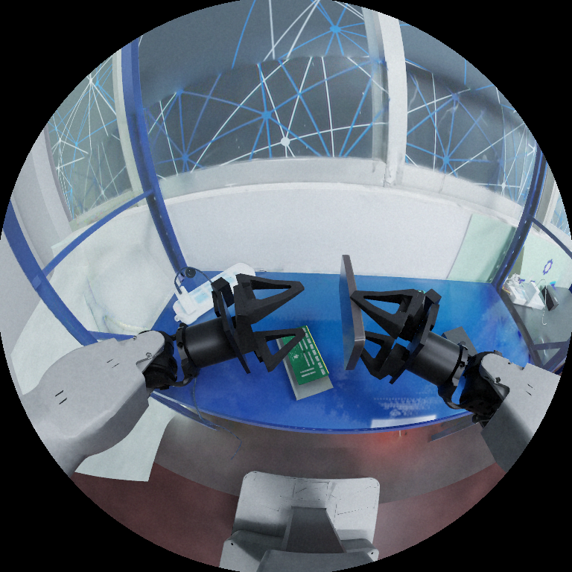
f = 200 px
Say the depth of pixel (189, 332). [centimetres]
21.8 cm
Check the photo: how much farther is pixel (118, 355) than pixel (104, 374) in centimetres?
2.6 cm
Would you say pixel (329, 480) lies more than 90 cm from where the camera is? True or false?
false
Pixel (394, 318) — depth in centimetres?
17.7 cm
